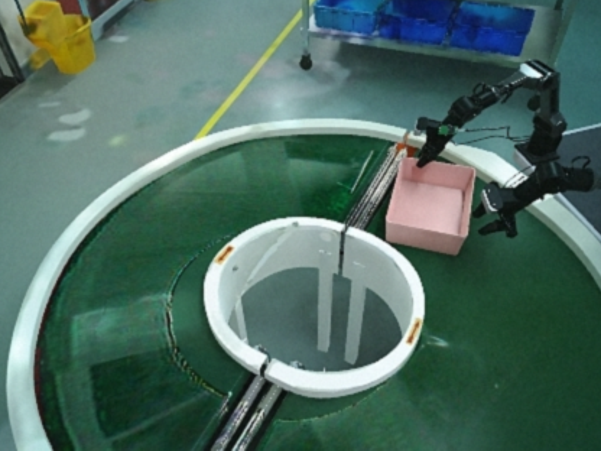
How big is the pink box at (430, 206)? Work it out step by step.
True size: about 23.9 cm
Edge pixels: (390, 200), (470, 212)
Size in pixels = sqrt((470 - 390)^2 + (212 - 200)^2) = 81 px
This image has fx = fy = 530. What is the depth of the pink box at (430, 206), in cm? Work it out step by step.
Depth = focal length * true size / size in pixels = 530 * 23.9 / 81 = 156.4 cm
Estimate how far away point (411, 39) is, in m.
3.254
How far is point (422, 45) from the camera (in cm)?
321.3
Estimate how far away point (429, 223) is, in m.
1.686
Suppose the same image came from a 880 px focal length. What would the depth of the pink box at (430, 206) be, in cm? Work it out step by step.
Depth = focal length * true size / size in pixels = 880 * 23.9 / 81 = 259.7 cm
